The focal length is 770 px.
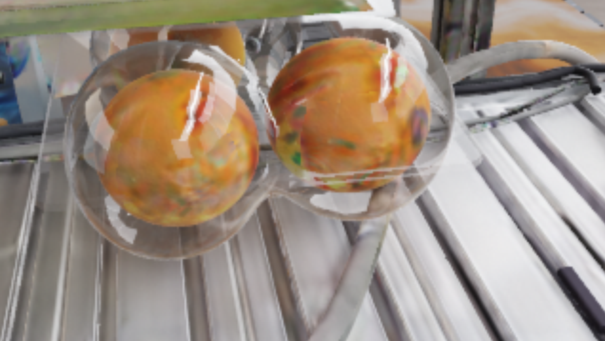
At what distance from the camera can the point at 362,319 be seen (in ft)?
1.09

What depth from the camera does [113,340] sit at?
33.7cm

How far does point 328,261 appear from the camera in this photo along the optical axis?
0.36 meters

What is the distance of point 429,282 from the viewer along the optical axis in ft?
1.16

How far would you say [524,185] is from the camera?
41.6cm

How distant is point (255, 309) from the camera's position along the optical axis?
0.34 m

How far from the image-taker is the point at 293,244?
37.5cm

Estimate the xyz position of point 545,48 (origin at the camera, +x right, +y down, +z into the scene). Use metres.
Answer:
(0.163, -0.083, 0.555)

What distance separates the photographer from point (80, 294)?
1.127 feet

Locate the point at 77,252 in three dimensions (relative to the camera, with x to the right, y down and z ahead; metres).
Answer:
(-0.110, 0.040, 0.369)

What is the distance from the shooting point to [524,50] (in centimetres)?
53.5
